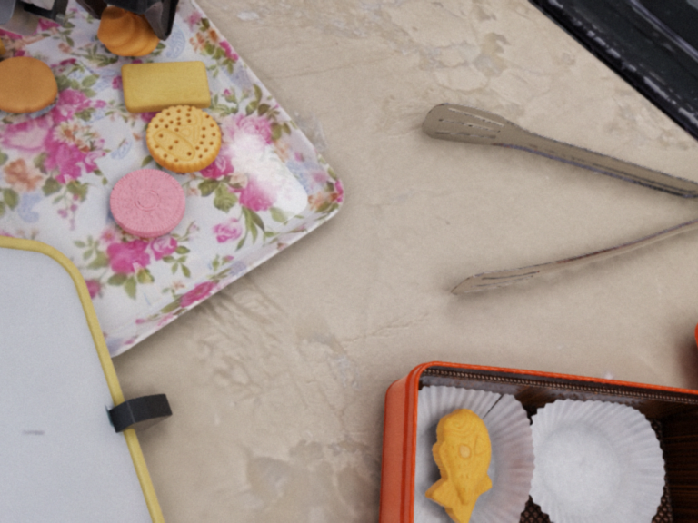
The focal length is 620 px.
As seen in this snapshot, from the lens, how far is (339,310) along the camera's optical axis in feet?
1.327

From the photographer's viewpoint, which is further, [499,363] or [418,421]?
[499,363]

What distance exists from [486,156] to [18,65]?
0.332m

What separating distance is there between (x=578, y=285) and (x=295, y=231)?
208mm

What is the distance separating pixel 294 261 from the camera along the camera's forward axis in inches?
16.19

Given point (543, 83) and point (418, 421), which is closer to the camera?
point (418, 421)

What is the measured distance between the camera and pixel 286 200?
423 mm

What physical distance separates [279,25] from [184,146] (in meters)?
0.140

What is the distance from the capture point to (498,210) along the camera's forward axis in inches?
17.93

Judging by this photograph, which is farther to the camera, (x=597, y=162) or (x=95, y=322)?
(x=597, y=162)

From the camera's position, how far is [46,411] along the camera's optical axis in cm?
29.5

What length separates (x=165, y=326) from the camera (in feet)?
1.248

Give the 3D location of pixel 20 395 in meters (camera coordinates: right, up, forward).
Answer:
(-0.151, -0.062, 0.288)

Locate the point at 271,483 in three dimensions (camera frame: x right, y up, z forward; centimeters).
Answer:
(-4.5, -12.8, 35.8)

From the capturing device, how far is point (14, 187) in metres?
0.392

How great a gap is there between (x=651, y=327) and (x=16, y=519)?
0.405m

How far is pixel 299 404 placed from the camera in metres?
0.378
